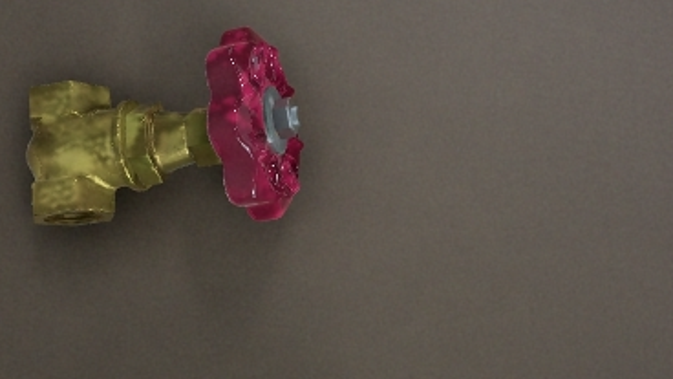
How far is it from pixel (22, 378) over to the brass valve at (260, 171)? Measure in metres. A rough figure will do.
0.10

How far is it from pixel (319, 222) over to pixel (203, 196)? Measure in metres. A rough figure will do.
0.04

How far is it from pixel (498, 88) over to pixel (161, 61)? Measure in metres. A rough figure will do.
0.10

How far is it from pixel (251, 242) over to pixel (395, 240)? Measure in metres. A rough figure will do.
0.04

farther from camera: the brass valve at (260, 171) than pixel (395, 240)? (yes/no)
No

Pixel (498, 88) is how far from the camera? Measure in metres. A rough figure will do.
0.31

How far away from the viewer does pixel (161, 61) sit? Measure in metres. A rough figure will do.
0.31

What's the range from the camera to pixel (203, 196)? Measure in metres. A rough figure will do.
0.31

